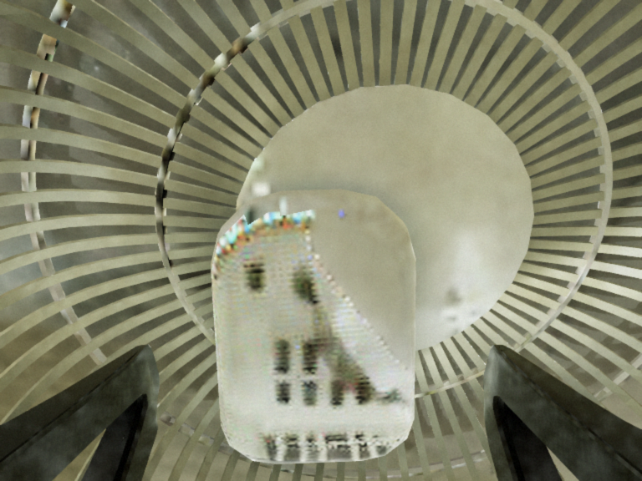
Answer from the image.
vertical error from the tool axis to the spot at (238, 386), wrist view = 14 mm down
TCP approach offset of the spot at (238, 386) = 6 mm
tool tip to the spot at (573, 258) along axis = 30 mm
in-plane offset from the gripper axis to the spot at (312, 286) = 1 mm to the left / 19 mm up
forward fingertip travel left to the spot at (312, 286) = 9 mm
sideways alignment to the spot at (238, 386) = 23 mm to the left
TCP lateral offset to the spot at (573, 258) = 78 mm to the right
